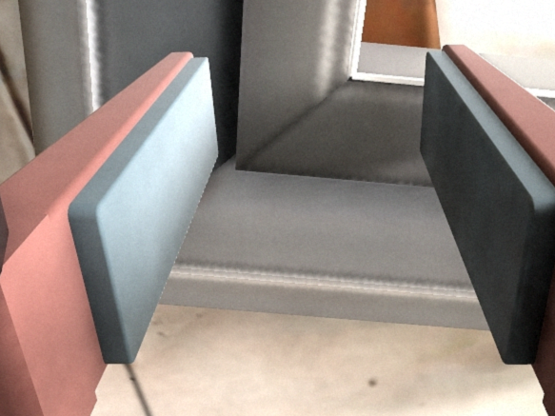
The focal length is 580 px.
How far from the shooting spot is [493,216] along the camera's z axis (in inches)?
2.47

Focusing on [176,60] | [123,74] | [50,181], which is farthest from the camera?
[123,74]

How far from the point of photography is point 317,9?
0.341 feet

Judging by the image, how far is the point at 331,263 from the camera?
0.463 feet

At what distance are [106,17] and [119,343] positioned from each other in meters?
0.079

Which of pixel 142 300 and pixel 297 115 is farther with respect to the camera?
pixel 297 115

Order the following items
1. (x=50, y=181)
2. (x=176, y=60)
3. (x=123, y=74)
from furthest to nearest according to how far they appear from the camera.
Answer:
(x=123, y=74) > (x=176, y=60) > (x=50, y=181)

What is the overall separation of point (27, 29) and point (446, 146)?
0.094 meters

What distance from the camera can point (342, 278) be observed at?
0.143 m

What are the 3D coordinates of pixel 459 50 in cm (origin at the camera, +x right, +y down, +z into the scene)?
(3.1, -2.7, 9.8)

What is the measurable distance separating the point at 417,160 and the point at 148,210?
64mm

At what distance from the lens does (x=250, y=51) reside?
0.354 ft

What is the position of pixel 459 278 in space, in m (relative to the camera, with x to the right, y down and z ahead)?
(0.045, 0.017, 0.142)

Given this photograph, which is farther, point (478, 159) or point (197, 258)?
point (197, 258)

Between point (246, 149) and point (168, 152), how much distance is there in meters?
0.039

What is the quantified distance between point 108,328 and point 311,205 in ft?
0.259

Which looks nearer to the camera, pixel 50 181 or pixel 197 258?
pixel 50 181

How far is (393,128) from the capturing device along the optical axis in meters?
0.113

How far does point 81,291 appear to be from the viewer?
2.27 inches

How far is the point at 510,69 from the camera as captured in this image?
127 mm

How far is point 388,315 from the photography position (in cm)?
15.5

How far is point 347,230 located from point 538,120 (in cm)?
7.4

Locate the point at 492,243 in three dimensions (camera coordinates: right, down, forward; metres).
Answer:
(0.024, 0.004, 0.063)
